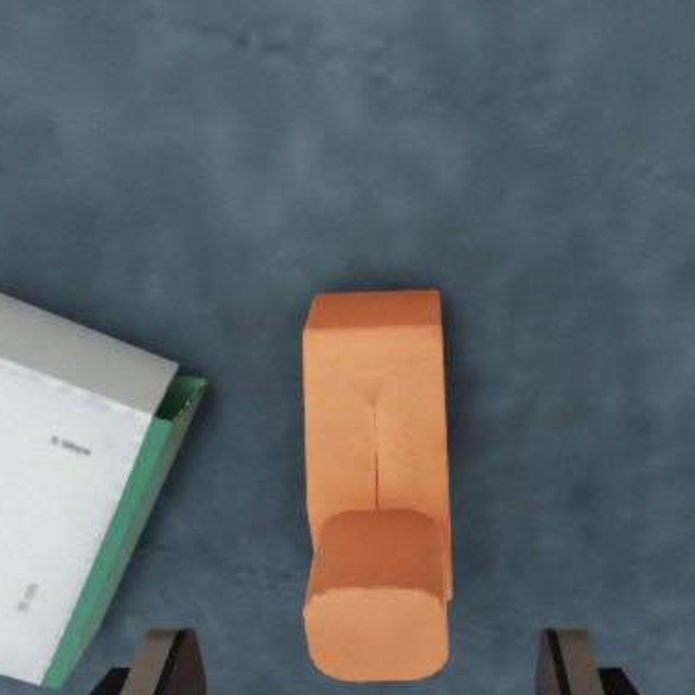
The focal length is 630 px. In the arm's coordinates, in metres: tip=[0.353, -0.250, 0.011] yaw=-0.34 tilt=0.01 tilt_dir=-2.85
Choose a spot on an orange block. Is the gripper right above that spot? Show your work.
Orange block: at (371, 424)
Where the gripper would land: (373, 604)
Gap right in the picture: about -0.002 m
Gap up in the picture: about 0.021 m
Picture right, in the arm's axes = (cos(yaw), sin(yaw)) = (cos(-0.34), sin(-0.34)) = (0.943, -0.333)
Picture up, in the arm's axes = (-sin(yaw), cos(yaw)) = (0.333, 0.943)
Move = gap right * picture right + gap up * picture up = -0.002 * (0.943, -0.333) + 0.021 * (0.333, 0.943) = (0.005, 0.020) m
Goal = tip + move = (0.353, -0.250) + (0.005, 0.020) = (0.358, -0.230) m
Length of the move = sqrt(0.005^2 + 0.020^2) = 0.021 m
Lined up (within 0.02 m)? 0.021 >= 0.02, so no
